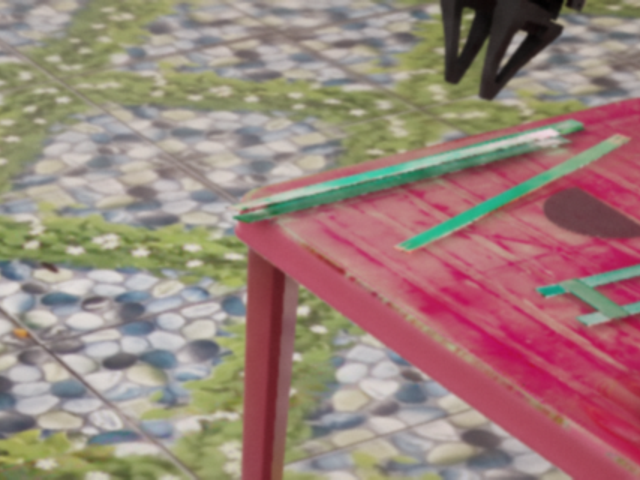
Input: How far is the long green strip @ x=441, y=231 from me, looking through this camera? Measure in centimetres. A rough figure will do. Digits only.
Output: 162
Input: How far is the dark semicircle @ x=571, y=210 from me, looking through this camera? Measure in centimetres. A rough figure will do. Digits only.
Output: 166
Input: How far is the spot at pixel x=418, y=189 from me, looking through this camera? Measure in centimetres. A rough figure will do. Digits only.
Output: 170
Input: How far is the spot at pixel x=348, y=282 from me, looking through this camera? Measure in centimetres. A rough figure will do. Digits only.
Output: 156
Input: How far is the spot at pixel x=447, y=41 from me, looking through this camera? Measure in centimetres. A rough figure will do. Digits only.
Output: 169
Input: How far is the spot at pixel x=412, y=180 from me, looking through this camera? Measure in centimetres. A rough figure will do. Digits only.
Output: 171
